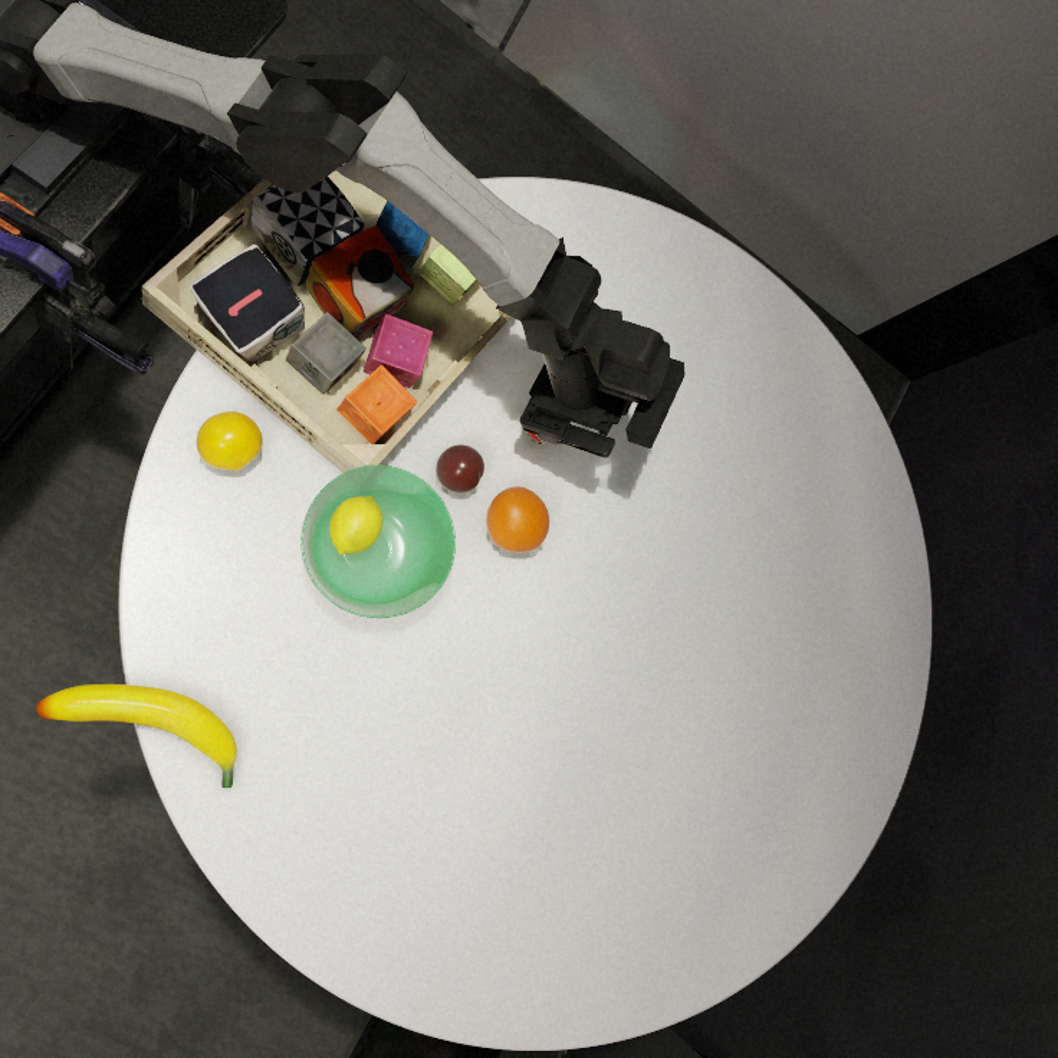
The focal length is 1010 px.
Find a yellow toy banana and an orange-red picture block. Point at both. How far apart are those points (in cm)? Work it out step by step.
Yellow toy banana: at (209, 728), depth ≈ 95.5 cm
Orange-red picture block: at (335, 279), depth ≈ 103.5 cm
Difference in the image plane ≈ 44.9 cm
Depth difference = 103.5 - 95.5 = 8.0 cm
Distance = sqrt(difference in the image plane^2 + depth difference^2) = sqrt(44.9^2 + 8.0^2) = 45.6 cm
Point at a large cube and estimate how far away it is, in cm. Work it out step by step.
Location: (250, 311)
Opposite edges: (221, 263), (279, 344)
Apparent size = sqrt((279 - 221)^2 + (344 - 263)^2) = 100 px
Physical size ≈ 10.1 cm
Depth = focal length * physical size / apparent size = 1010 * 10.1 / 100 = 102.0 cm
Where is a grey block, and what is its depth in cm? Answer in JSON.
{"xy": [338, 345], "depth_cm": 105.0}
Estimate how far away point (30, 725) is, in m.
1.55
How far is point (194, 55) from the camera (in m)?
0.82
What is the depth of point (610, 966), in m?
1.11
